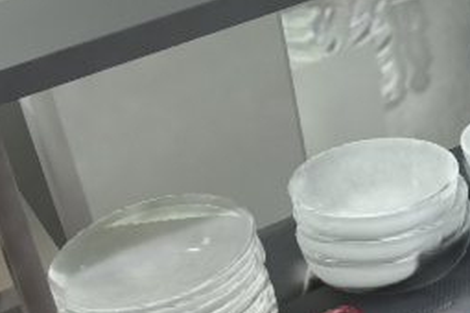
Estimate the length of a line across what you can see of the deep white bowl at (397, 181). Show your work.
True size ≈ 19.4 cm
Opposite edges: (287, 188), (457, 188)
Size in the image = 457 - 287 = 170 px
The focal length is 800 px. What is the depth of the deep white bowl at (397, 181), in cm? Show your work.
Distance = focal length * true size / size in the image = 800 * 19.4 / 170 = 91.3 cm
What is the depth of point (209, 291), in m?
0.744
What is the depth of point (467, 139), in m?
1.069
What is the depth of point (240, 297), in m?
0.774
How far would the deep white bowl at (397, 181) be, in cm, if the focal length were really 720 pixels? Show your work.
Distance = focal length * true size / size in the image = 720 * 19.4 / 170 = 82.2 cm
